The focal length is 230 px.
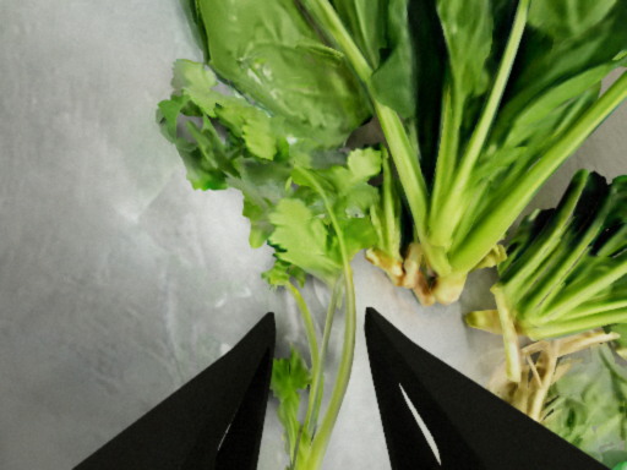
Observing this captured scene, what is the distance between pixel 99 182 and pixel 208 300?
7.5cm

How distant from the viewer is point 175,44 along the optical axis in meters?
0.12

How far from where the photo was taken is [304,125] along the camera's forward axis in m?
0.13

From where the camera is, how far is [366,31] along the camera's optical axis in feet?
0.36

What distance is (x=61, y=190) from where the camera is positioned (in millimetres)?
104

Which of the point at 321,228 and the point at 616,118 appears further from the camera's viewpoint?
the point at 616,118

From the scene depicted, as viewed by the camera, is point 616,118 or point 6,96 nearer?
point 6,96

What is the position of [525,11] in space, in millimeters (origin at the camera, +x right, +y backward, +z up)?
(75, -81, 79)

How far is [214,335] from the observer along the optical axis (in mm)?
113

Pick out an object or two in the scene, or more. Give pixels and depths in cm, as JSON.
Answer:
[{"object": "spinach plant", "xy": [579, 296], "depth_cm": 11.9}, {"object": "small herb sprig", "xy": [261, 146], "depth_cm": 10.0}, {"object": "tan plant stalk", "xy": [546, 372], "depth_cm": 15.0}]

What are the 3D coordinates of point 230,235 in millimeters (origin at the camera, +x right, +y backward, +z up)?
(-43, -120, 0)

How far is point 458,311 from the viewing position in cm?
15.0

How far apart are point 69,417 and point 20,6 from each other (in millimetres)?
188

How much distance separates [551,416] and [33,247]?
11.54 inches

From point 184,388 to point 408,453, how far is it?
0.235ft

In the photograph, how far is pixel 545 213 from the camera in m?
0.15

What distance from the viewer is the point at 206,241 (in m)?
0.12

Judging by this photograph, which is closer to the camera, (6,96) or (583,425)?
(6,96)
